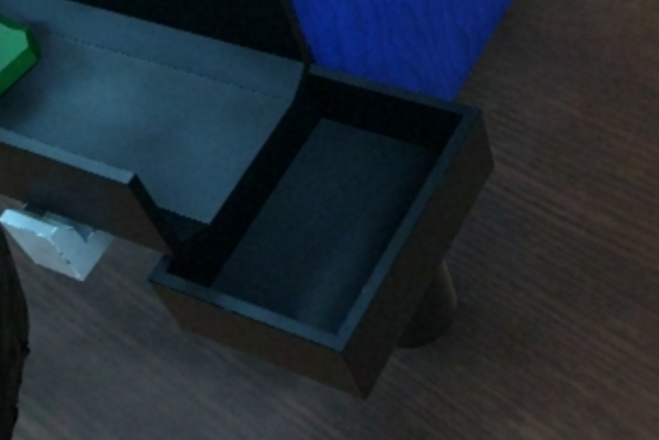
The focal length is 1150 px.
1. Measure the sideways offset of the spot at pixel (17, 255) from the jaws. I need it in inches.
left: 5.4 inches
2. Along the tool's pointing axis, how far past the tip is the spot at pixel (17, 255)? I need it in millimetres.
about 177 millimetres
